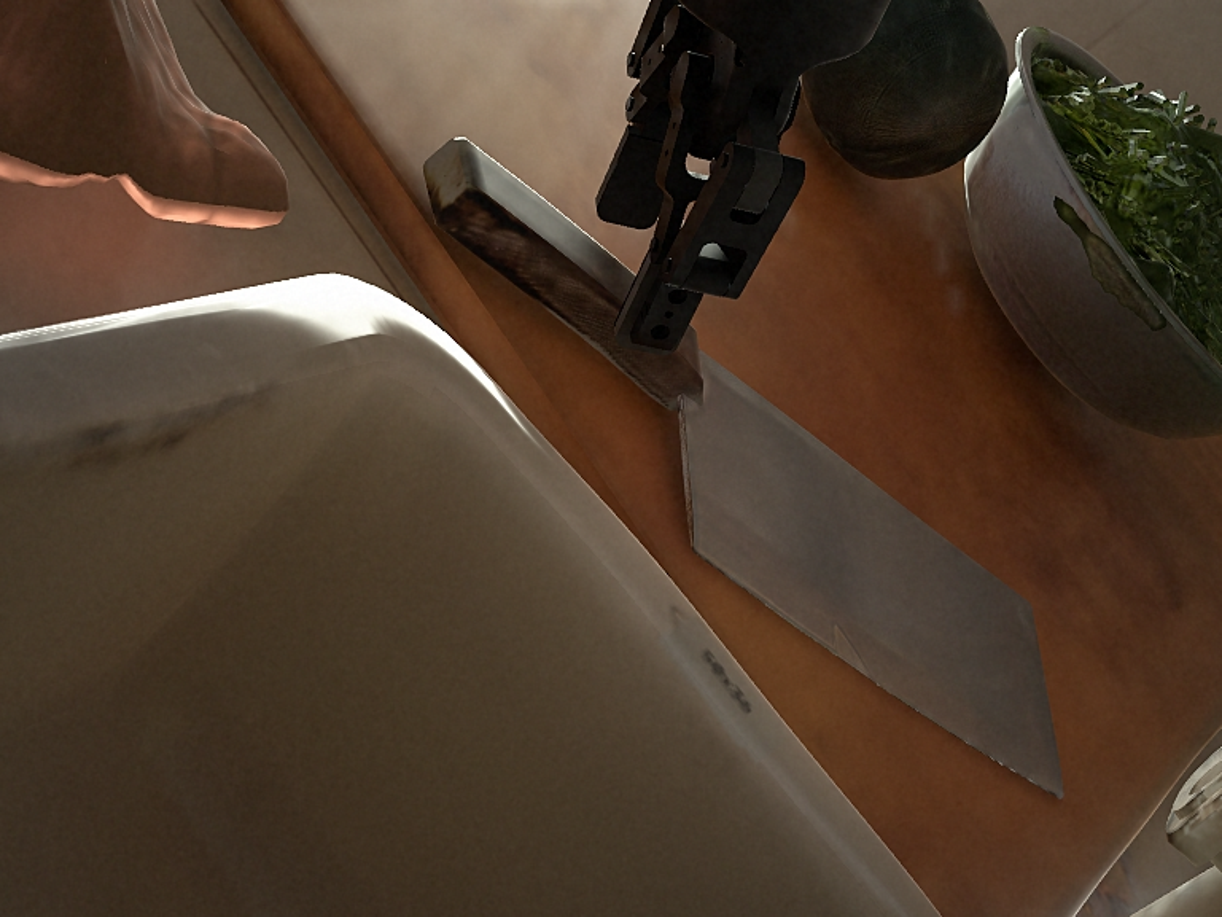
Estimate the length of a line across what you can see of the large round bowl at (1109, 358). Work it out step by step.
Actual span ≈ 18.7 cm
Edges: (1015, 70), (1139, 431)
Apparent span = √((1139 - 1015)² + (431 - 70)²) = 382 px
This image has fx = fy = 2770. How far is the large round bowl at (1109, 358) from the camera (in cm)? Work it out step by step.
Depth = focal length × actual span / apparent span = 2770 × 18.7 / 382 = 135.6 cm
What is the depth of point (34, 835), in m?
0.777
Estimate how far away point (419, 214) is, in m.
0.920
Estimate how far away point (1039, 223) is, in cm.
131.7
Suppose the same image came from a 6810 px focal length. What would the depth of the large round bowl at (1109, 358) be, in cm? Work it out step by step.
Depth = focal length × actual span / apparent span = 6810 × 18.7 / 382 = 333.4 cm
